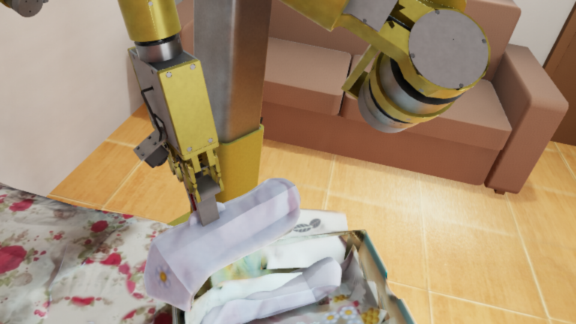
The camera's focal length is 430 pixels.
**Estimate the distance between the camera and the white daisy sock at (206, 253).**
~50.3 centimeters.

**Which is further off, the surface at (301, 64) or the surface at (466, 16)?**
The surface at (301, 64).

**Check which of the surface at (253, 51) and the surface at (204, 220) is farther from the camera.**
The surface at (253, 51).

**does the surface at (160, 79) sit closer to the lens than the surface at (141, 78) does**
Yes.

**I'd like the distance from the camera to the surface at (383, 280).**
~70.9 centimeters.

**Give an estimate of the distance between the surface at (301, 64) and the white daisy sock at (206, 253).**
~202.1 centimeters.

